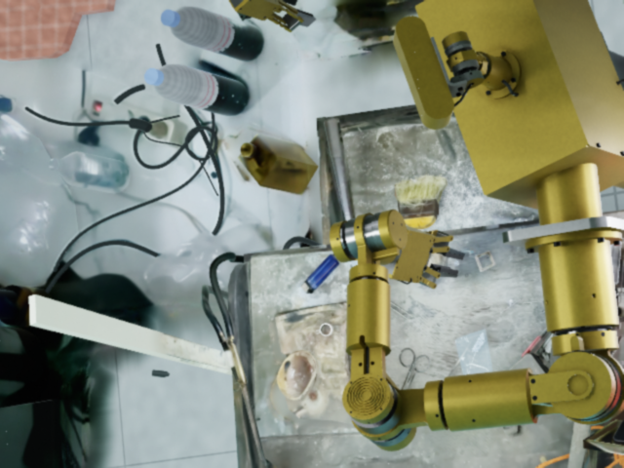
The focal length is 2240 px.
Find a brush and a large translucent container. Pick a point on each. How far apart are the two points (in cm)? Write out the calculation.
Brush: pixel (423, 214), depth ≈ 390.5 cm
Large translucent container: pixel (32, 225), depth ≈ 506.0 cm
Difference in the image plane ≈ 79.5 cm
Depth difference = 506.0 - 390.5 = 115.5 cm
Total distance = √(difference in the image plane² + depth difference²) = √(79.5² + 115.5²) = 140.2 cm
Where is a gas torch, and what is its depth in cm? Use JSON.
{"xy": [235, 363], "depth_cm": 389.5}
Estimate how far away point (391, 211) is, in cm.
337.1
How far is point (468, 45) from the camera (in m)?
3.075
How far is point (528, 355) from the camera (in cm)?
366.3
